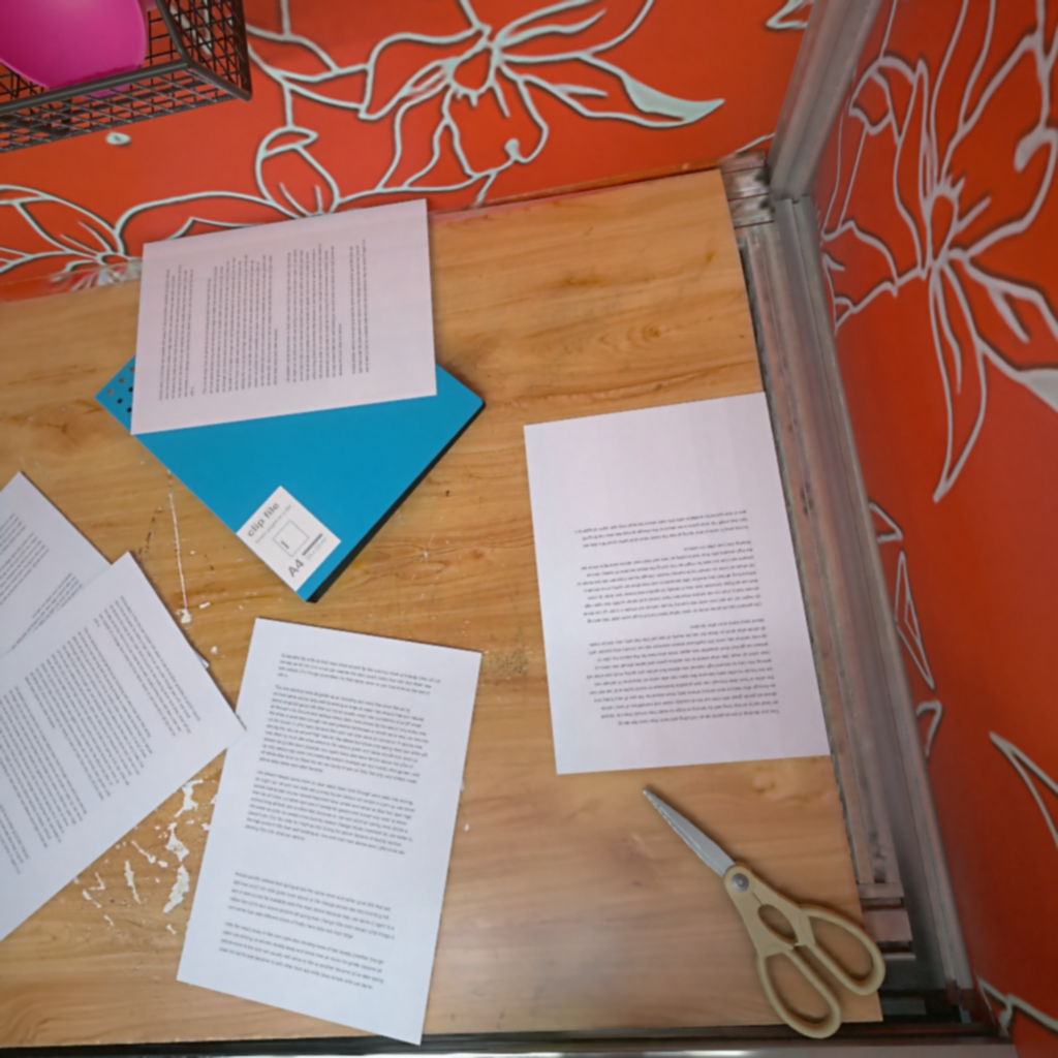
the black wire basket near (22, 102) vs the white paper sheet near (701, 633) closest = the black wire basket
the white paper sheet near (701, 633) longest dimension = 30 centimeters
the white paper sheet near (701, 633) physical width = 21 centimeters
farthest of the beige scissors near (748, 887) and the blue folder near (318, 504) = the blue folder
